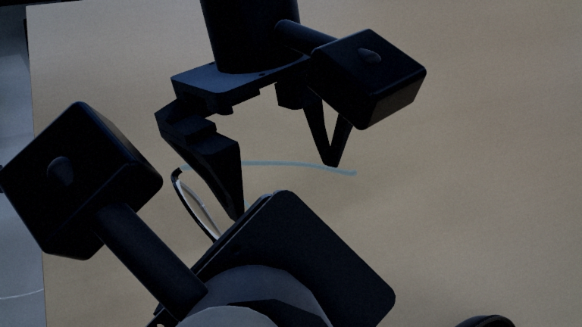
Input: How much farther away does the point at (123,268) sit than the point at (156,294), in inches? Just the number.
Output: 8.5
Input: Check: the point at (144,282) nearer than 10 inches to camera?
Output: Yep.
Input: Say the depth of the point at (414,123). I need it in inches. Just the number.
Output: 19.5
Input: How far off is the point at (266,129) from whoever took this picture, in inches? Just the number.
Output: 18.2
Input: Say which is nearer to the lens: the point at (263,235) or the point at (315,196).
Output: point at (263,235)
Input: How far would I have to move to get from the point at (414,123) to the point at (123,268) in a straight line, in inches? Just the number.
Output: 13.7
